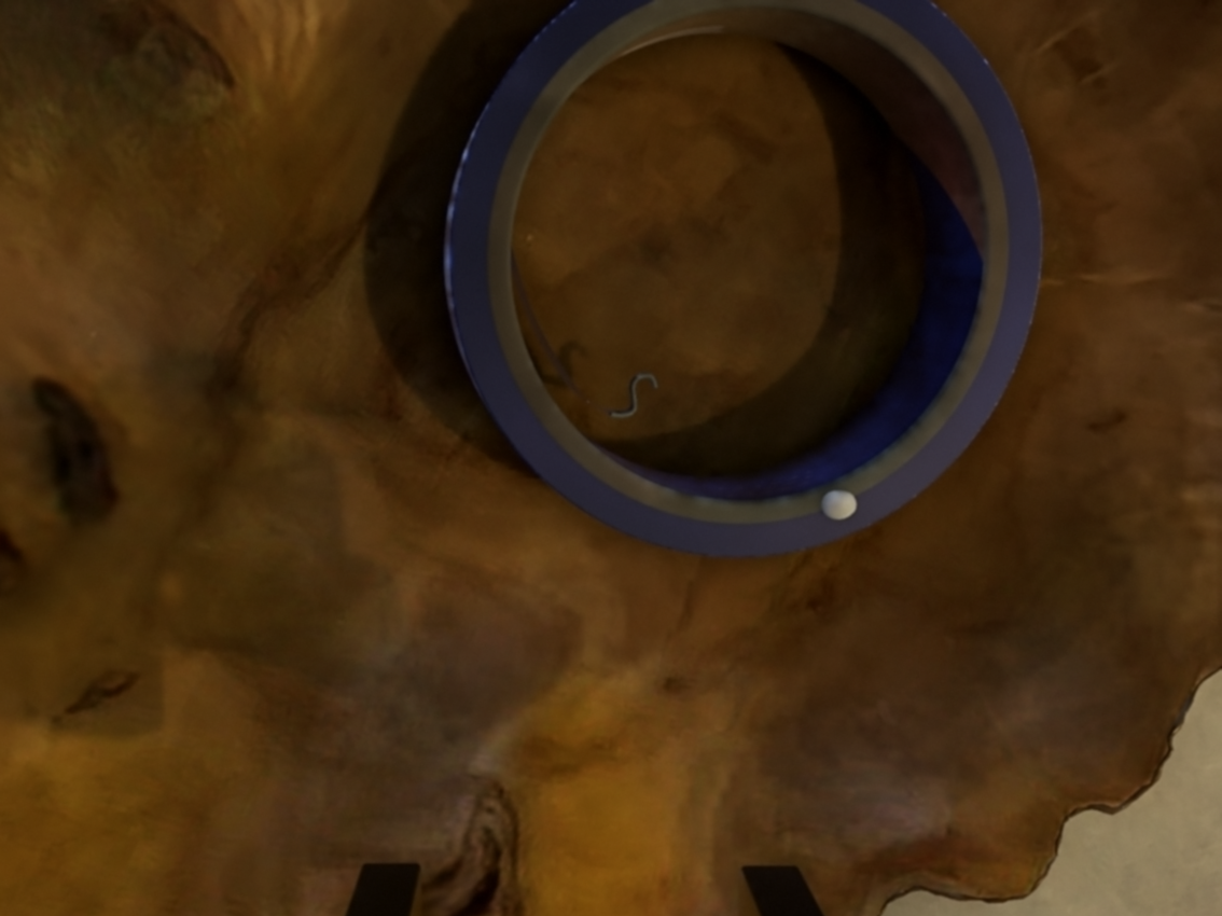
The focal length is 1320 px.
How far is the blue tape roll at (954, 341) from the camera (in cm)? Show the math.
Real size ≈ 9.5 cm
Edges: (445, 278), (1039, 278)
Apparent size = 1039 − 445 = 594 px
Distance from the camera = focal length × real size ÷ apparent size = 1320 × 9.5 ÷ 594 = 21.1 cm
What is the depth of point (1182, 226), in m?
0.232
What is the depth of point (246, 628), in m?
0.227
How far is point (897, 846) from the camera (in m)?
0.224
